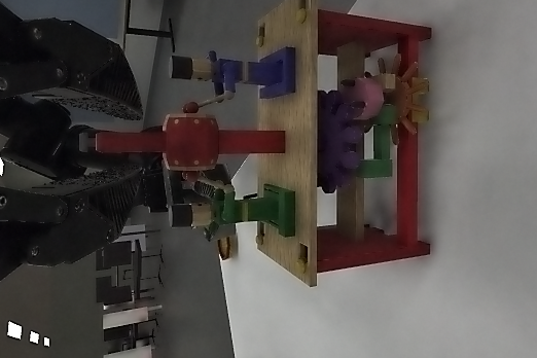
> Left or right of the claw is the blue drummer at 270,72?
right
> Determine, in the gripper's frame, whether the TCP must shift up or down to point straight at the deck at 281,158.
down
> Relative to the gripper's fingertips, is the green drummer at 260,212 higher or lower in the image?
lower
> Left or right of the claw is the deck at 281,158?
right
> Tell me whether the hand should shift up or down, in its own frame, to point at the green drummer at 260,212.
down
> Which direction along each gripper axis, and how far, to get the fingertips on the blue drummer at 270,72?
right: 7.5 cm; up: 4.8 cm; forward: 5.0 cm
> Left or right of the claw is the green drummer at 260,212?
right
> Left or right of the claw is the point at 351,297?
right
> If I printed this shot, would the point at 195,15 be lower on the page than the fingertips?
no
